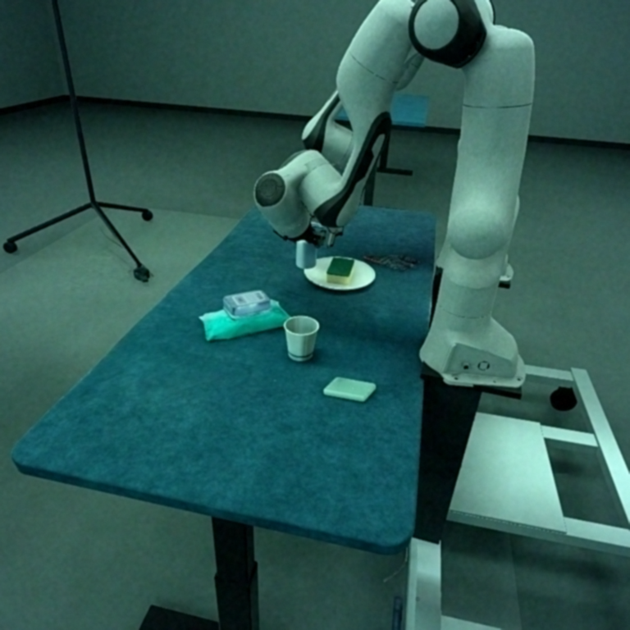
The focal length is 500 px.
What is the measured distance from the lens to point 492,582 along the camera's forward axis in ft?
4.690

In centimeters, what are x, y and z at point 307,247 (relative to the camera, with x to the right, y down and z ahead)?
(-2.0, -17.6, 130.4)

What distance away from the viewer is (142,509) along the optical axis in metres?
1.584

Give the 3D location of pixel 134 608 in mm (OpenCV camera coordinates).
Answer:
(-480, 778, 1327)

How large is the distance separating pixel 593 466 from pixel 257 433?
1487 mm

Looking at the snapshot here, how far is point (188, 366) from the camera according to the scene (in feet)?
3.469

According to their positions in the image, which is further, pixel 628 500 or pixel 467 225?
pixel 628 500

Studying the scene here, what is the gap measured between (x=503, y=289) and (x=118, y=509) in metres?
2.352

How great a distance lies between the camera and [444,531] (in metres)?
1.566

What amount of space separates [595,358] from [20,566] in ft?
8.022

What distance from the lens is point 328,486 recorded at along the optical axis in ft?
2.646

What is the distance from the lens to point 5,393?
2016 mm

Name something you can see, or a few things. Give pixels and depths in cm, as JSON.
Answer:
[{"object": "white paper cup", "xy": [298, 339], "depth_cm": 105.1}]

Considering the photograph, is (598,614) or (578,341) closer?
(598,614)

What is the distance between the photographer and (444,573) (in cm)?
144.6

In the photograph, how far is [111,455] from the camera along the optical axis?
0.842 m

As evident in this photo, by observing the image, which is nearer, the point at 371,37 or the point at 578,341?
the point at 371,37

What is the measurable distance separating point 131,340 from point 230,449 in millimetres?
417
